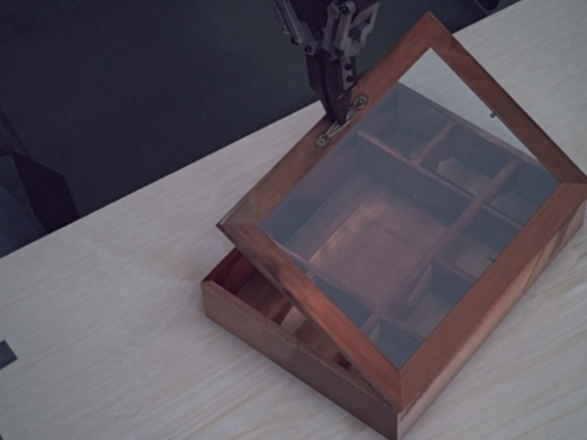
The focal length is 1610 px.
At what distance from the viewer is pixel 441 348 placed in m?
1.20

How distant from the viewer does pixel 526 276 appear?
4.190 ft

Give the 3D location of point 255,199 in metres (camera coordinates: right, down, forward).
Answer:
(-0.028, -0.015, 1.179)

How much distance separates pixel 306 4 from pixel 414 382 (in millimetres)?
287

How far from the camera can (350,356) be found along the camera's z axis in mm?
1173

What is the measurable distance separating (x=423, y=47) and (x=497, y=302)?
208 mm

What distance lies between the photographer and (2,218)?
6.138ft

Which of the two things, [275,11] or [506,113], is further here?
[506,113]

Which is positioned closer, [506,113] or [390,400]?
[390,400]

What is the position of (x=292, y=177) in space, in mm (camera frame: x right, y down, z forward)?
(-1, -31, 1194)

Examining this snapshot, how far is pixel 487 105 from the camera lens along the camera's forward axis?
1273mm

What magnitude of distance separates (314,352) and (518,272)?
171 millimetres

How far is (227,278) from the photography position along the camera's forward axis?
4.203ft

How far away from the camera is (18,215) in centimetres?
191.9

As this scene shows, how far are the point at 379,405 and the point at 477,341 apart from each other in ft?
0.36

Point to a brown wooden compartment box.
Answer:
(402, 267)

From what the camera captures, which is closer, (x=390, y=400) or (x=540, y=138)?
(x=390, y=400)

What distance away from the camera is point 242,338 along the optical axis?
1.28 m
